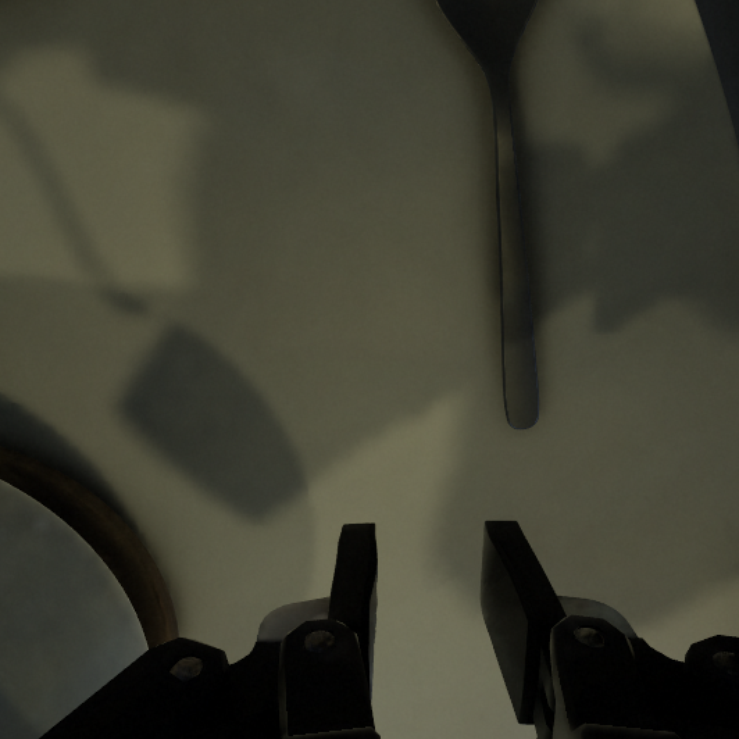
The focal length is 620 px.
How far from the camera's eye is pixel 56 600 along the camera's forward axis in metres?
0.191

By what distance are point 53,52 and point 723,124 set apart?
225mm

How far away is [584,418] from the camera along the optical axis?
0.244m

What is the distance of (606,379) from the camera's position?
24.1 centimetres

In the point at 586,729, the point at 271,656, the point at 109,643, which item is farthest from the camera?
the point at 109,643

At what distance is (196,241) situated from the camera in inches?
9.03

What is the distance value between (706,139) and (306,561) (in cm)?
21.8

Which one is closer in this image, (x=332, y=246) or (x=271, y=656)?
(x=271, y=656)

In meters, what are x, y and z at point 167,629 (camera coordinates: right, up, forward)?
(-0.086, -0.111, 0.255)

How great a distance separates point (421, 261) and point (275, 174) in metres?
0.059

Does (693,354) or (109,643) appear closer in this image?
(109,643)

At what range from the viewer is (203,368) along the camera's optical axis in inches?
9.44

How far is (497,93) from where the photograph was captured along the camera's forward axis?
0.684 ft

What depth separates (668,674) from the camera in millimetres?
89

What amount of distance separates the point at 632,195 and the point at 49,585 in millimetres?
236

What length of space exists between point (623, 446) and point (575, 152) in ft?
0.369

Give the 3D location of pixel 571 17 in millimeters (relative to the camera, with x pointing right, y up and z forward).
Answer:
(65, 113, 213)

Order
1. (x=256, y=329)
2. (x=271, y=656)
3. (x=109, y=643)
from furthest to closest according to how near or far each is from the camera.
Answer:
(x=256, y=329), (x=109, y=643), (x=271, y=656)

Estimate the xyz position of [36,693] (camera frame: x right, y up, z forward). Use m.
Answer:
(-0.092, -0.090, 0.165)

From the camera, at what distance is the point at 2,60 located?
21.7 centimetres

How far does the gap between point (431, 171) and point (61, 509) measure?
0.623 feet

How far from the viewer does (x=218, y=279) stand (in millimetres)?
232

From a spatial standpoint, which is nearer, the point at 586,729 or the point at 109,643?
the point at 586,729
